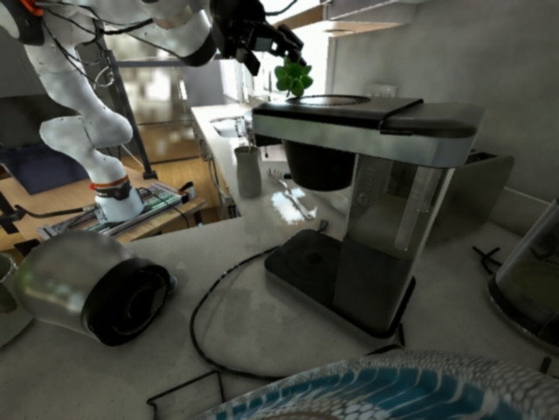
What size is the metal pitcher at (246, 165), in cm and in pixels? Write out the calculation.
Real span ≈ 17.8 cm
Edges: (245, 146), (250, 198)
Span in the image = √((250 - 245)² + (198 - 146)²) = 52 px
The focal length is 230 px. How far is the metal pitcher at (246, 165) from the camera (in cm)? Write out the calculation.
Depth = focal length · real span / span in the image = 230 · 17.8 / 52 = 78.7 cm
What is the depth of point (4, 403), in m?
0.321
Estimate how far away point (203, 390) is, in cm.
32.9
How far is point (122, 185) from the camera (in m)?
0.898
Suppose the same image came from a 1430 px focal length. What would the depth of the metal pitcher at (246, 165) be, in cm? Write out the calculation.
Depth = focal length · real span / span in the image = 1430 · 17.8 / 52 = 489.5 cm
